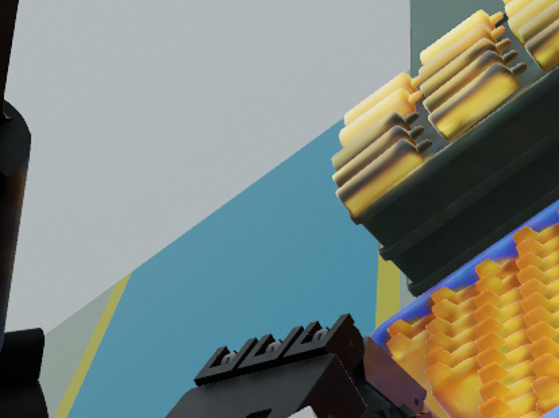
From the lens, pixel x=381, y=217 is about 1.189 m away.
From the viewpoint of this photo, pixel x=358, y=216 is 1.188 m away.
Pixel x=208, y=398 appears at a camera distance of 0.769 m.
Comparing how far pixel x=404, y=336 and pixel x=20, y=371 are from the camera, the farther is pixel x=404, y=336.
As far as I can tell, pixel x=482, y=189 is 1.172 m from the camera.
